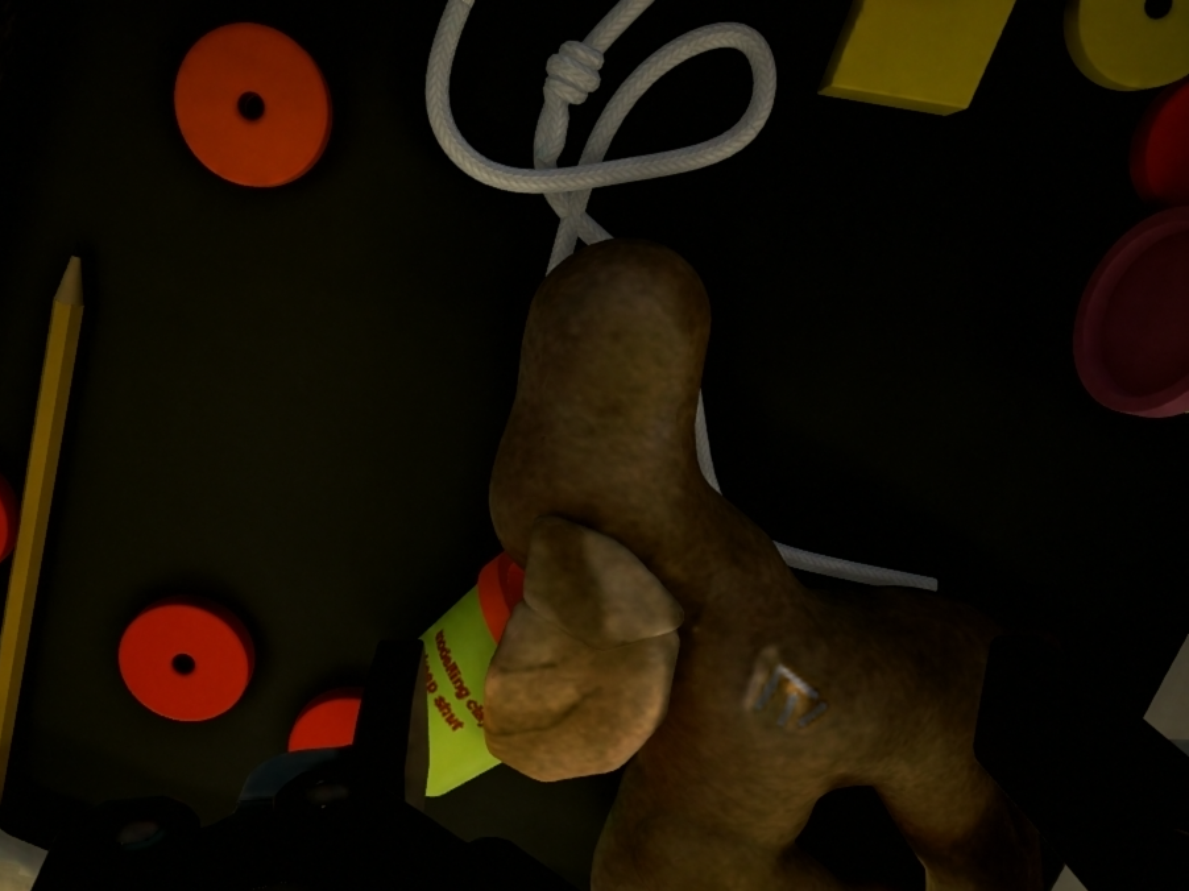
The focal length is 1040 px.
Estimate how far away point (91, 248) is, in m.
0.261
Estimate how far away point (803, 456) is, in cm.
28.0
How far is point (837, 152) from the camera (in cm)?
25.6
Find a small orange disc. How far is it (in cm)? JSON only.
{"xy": [295, 114], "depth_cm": 24.3}
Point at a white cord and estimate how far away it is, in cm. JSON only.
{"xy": [578, 59], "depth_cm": 24.1}
